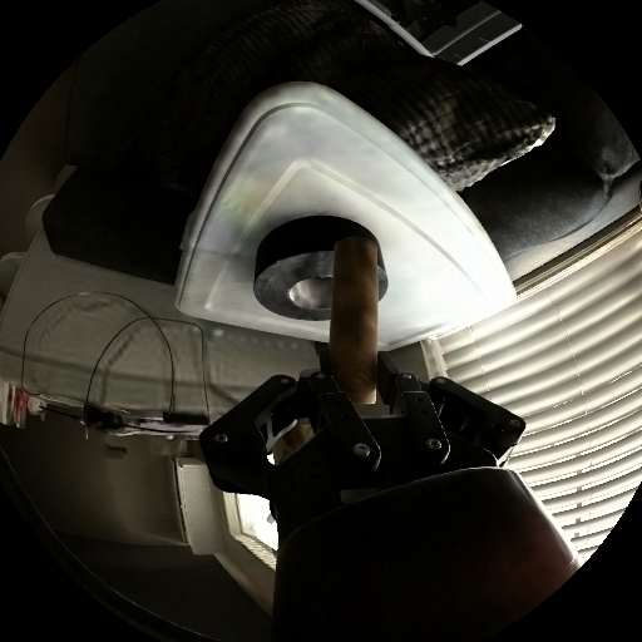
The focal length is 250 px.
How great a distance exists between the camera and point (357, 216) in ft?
0.77

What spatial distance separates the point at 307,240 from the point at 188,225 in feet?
0.46

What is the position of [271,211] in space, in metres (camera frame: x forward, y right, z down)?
(0.223, -0.049, -0.108)

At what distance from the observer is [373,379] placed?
0.15 metres

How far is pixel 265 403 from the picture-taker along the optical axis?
9.6 cm

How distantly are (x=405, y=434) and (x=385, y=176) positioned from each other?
0.19 metres

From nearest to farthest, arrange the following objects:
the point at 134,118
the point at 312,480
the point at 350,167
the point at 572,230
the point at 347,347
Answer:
the point at 312,480 → the point at 347,347 → the point at 350,167 → the point at 572,230 → the point at 134,118

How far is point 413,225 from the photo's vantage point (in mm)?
239

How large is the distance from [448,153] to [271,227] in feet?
0.63

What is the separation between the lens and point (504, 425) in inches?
3.06

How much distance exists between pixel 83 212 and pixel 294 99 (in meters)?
0.53

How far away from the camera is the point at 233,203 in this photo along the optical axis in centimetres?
20.0

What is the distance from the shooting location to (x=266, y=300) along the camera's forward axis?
0.29 metres

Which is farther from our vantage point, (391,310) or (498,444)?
(391,310)

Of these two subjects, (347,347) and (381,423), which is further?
(347,347)

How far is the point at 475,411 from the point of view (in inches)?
3.72

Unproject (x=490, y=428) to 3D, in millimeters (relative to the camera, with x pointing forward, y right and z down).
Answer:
(78, 70, 44)
